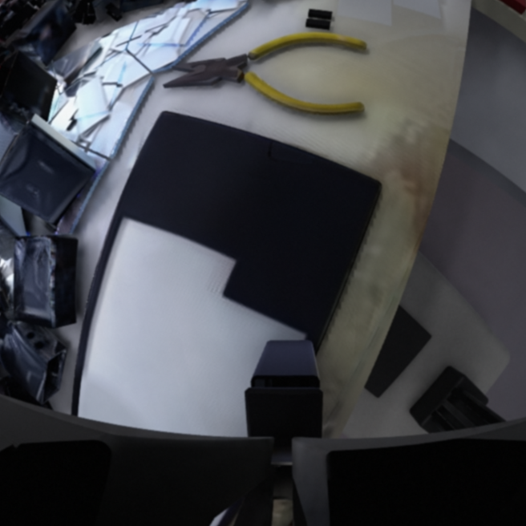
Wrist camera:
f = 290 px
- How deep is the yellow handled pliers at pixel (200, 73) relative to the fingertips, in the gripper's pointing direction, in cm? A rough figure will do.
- 3 centimetres
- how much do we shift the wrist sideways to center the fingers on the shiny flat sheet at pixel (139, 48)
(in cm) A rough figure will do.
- 11 centimetres left
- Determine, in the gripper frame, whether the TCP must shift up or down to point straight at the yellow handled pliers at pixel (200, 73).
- up
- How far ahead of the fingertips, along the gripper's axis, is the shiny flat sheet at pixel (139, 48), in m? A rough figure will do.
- 0.03 metres
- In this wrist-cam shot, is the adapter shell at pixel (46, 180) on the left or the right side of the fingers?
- left
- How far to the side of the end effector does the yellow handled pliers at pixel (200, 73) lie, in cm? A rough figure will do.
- 5 centimetres left
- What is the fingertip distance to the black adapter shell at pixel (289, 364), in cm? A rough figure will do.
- 3 centimetres
